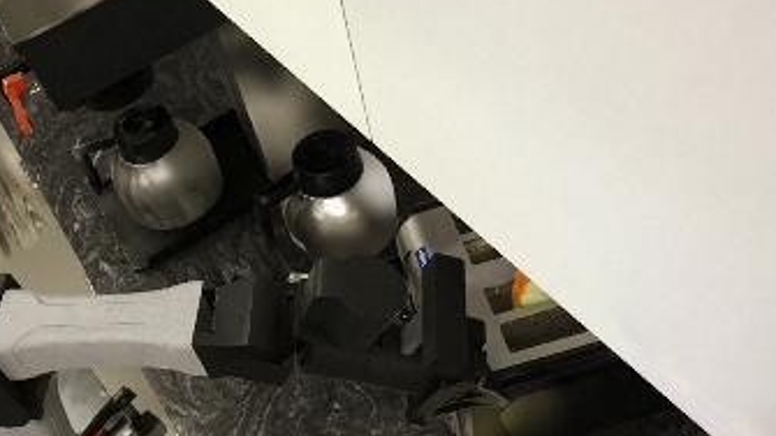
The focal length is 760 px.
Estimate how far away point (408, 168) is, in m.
0.570
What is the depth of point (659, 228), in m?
0.347
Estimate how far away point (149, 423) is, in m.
1.235
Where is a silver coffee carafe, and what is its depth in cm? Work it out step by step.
Pixel: (181, 193)
Endpoints: (92, 185), (219, 167)
Apparent span = √((219 - 92)² + (185 - 167)²) = 128 px
Actual span ≈ 21.0 cm
Distance = focal length × actual span / apparent span = 760 × 21.0 / 128 = 124.7 cm
